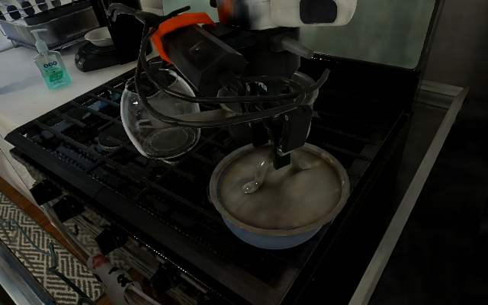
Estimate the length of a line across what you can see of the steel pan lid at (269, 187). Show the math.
Physical size ≈ 19.3 cm
Edge pixels: (209, 182), (349, 194)
Size in pixels = sqrt((349 - 209)^2 + (194 - 182)^2) = 141 px
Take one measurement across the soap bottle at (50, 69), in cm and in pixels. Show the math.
Physical size ≈ 7.3 cm
Edge pixels: (41, 74), (64, 64)
Size in pixels = sqrt((64 - 41)^2 + (74 - 64)^2) = 25 px
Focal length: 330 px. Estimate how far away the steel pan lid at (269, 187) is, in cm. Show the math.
Depth = focal length * physical size / size in pixels = 330 * 19.3 / 141 = 45.2 cm
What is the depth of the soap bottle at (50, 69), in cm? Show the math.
Depth = focal length * physical size / size in pixels = 330 * 7.3 / 25 = 96.4 cm
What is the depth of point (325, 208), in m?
0.430
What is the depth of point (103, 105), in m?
0.930
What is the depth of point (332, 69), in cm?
81.1
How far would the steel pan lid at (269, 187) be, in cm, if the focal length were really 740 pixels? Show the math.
Depth = focal length * physical size / size in pixels = 740 * 19.3 / 141 = 101.3 cm
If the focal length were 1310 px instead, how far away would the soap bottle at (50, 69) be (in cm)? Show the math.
Depth = focal length * physical size / size in pixels = 1310 * 7.3 / 25 = 382.5 cm
